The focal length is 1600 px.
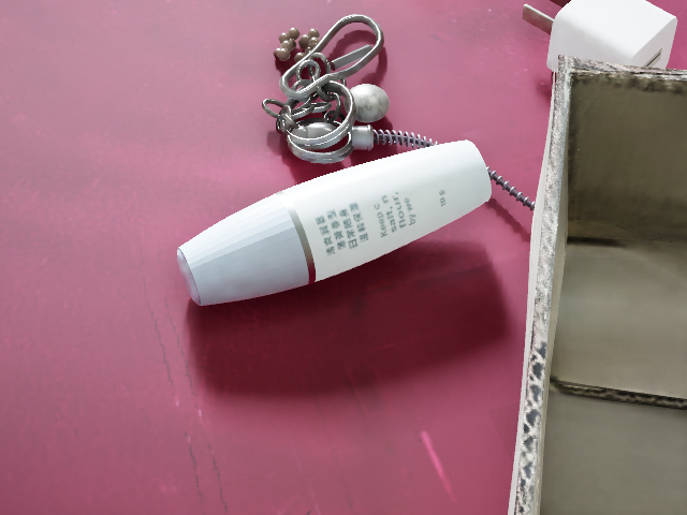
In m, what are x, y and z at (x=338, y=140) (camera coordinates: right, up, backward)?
(-0.001, 0.035, -0.479)

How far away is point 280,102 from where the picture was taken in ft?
1.611

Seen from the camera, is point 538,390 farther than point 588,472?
No

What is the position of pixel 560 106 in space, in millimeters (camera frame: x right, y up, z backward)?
(55, 38, -402)

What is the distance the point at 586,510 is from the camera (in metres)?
0.402

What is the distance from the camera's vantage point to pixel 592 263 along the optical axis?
1.469 ft

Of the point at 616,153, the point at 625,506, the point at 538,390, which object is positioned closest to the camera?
the point at 538,390

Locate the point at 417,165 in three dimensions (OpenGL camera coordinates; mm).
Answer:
(21, 26, -447)

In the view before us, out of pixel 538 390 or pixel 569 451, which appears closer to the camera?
pixel 538 390

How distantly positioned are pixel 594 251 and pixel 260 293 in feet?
0.311

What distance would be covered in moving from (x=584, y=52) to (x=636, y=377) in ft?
0.376

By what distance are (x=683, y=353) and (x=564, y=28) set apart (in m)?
0.116

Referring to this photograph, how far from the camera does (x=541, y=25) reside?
0.505m

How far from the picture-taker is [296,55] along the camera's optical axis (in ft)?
1.659

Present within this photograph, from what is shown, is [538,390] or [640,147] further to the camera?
[640,147]

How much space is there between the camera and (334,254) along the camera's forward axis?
43.9 centimetres

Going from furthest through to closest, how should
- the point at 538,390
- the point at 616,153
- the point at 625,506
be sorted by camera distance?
1. the point at 616,153
2. the point at 625,506
3. the point at 538,390

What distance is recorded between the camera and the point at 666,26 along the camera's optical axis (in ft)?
1.596

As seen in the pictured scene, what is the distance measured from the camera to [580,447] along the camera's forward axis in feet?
1.359

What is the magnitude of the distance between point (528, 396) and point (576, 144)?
103 mm

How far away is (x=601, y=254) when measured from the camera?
0.450 m

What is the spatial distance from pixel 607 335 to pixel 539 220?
3.7 cm

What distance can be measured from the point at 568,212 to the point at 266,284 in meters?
0.087
